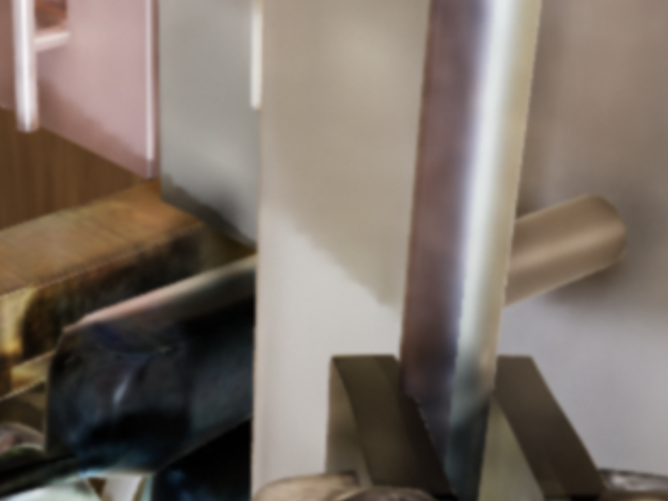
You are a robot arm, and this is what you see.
pixel [194, 72] compared to pixel [482, 207], nearer ... Pixel [482, 207]
measured depth of pixel [374, 463] ... 14.0 centimeters
range to pixel [658, 463] ... 17.4 centimeters
